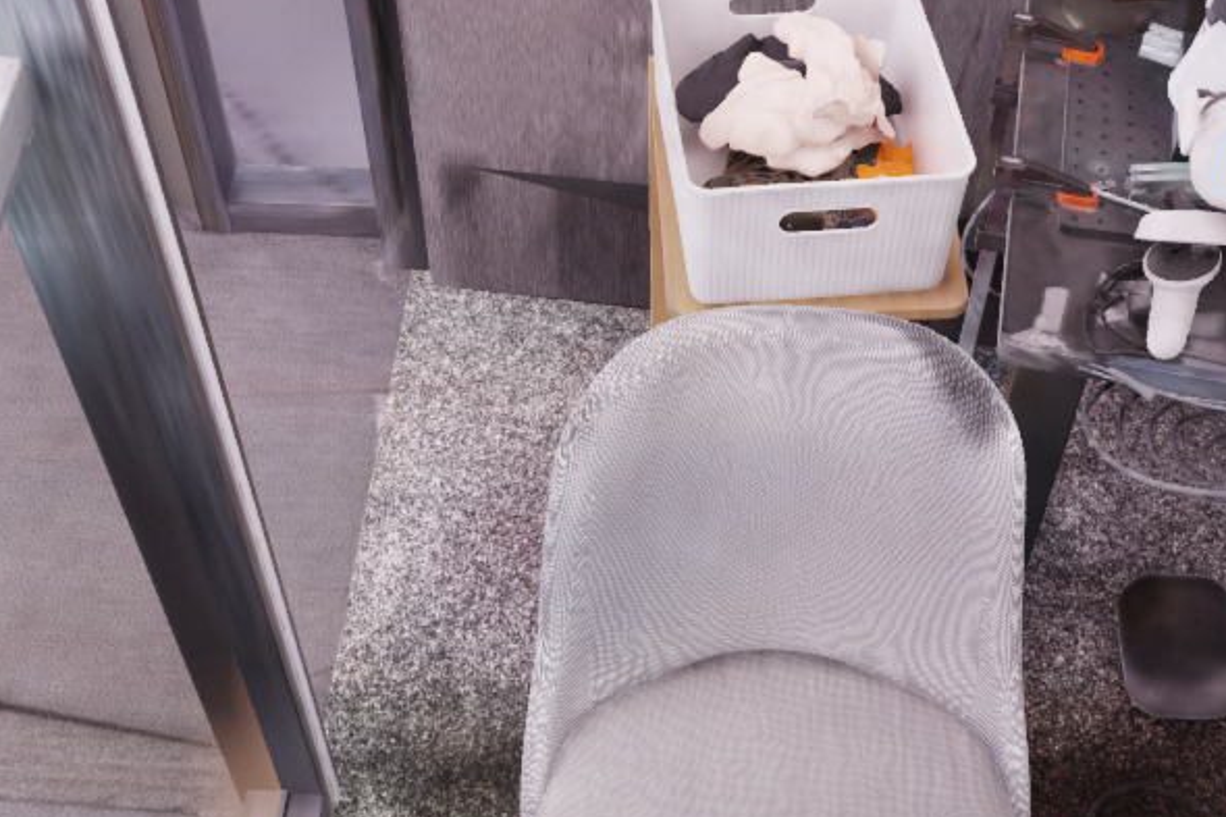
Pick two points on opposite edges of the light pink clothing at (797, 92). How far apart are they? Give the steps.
Real size ≈ 16.3 cm
Opposite edges: (739, 75), (887, 120)
Apparent size = sqrt((887 - 739)^2 + (120 - 75)^2) = 155 px
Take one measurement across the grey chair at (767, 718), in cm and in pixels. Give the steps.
Real size ≈ 48.4 cm
Opposite edges: (525, 718), (1023, 718)
Apparent size = 1023 - 525 = 498 px
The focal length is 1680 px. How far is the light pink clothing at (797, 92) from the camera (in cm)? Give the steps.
Distance = focal length * real size / apparent size = 1680 * 16.3 / 155 = 176.7 cm
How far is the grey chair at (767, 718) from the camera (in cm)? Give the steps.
Distance = focal length * real size / apparent size = 1680 * 48.4 / 498 = 163.3 cm
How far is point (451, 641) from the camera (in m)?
2.320
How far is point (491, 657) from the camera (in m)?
2.304
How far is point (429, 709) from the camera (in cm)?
225.7
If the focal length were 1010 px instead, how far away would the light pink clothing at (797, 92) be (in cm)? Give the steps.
Distance = focal length * real size / apparent size = 1010 * 16.3 / 155 = 106.2 cm
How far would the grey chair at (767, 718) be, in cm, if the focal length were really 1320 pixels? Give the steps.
Distance = focal length * real size / apparent size = 1320 * 48.4 / 498 = 128.3 cm
